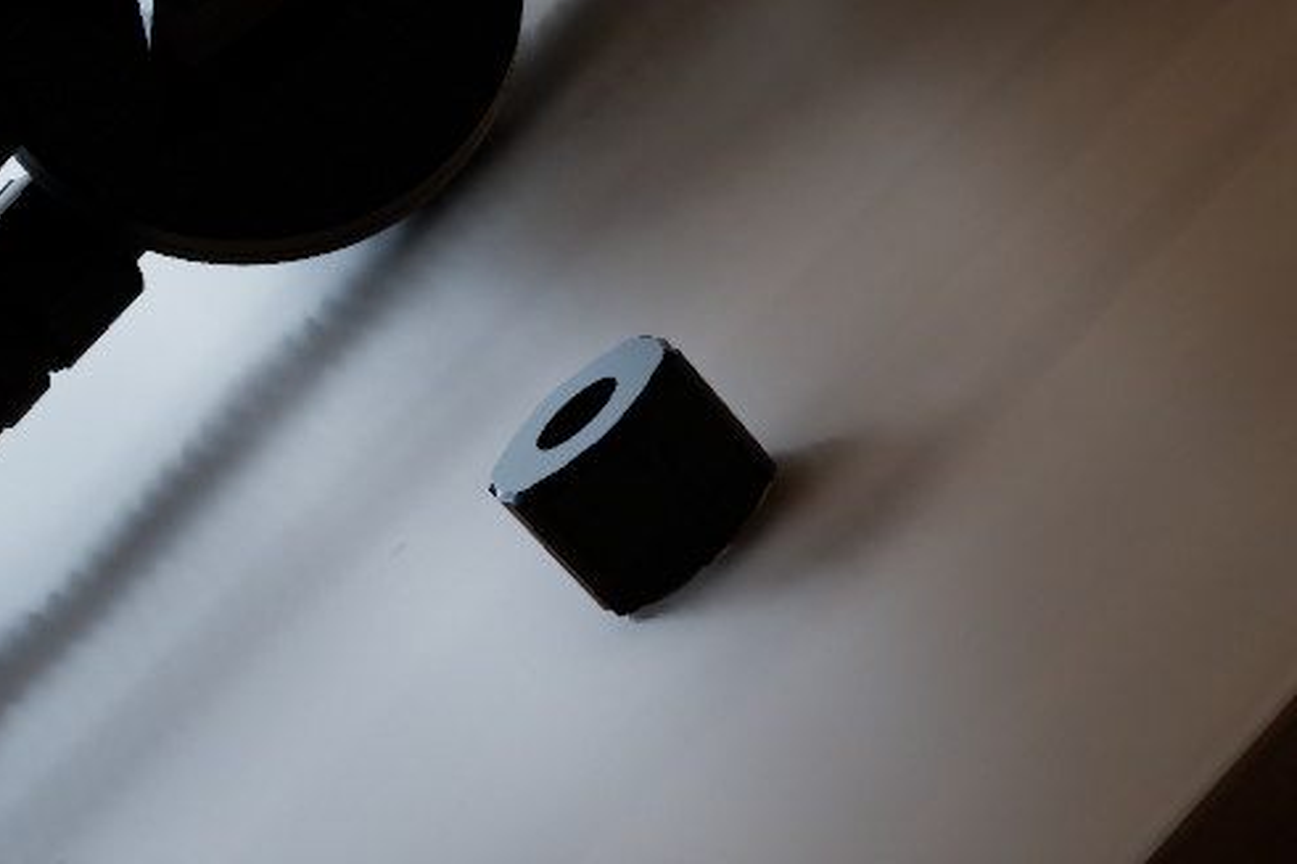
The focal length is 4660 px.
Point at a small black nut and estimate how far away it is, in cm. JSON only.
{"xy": [619, 511], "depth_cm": 40.7}
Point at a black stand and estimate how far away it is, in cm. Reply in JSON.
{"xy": [220, 40], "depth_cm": 54.5}
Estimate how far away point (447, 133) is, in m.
0.567
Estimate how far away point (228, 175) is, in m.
0.563
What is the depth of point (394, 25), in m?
0.570
